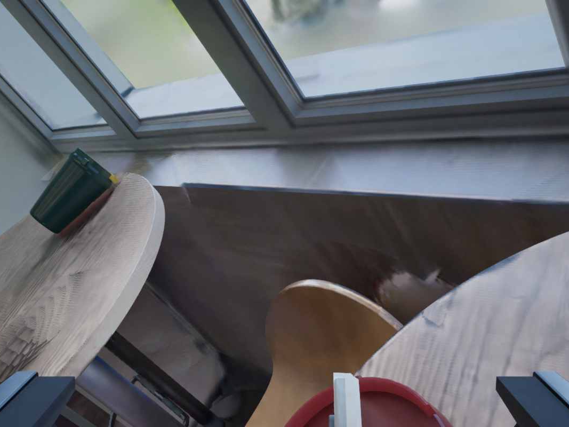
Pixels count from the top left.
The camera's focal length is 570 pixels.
[request] Find the distance between the dark green cup near (x=76, y=185) and the camera. Report lengths in cm.
[reply] 95.9
[request] What is the depth value of pixel (x=133, y=379)? Report lengths in cm.
[reply] 177.7
[request] Need depth of pixel (x=411, y=399) from the camera. Report lengths in cm.
[reply] 24.3
[request] In three-dimensional space, how far apart are the dark green cup near (x=76, y=185) and pixel (x=64, y=213)? Report lengths in cm.
[reply] 5.1
[request] What is the distance between the camera and pixel (x=322, y=335)? Report lengths in cm.
[reply] 77.5
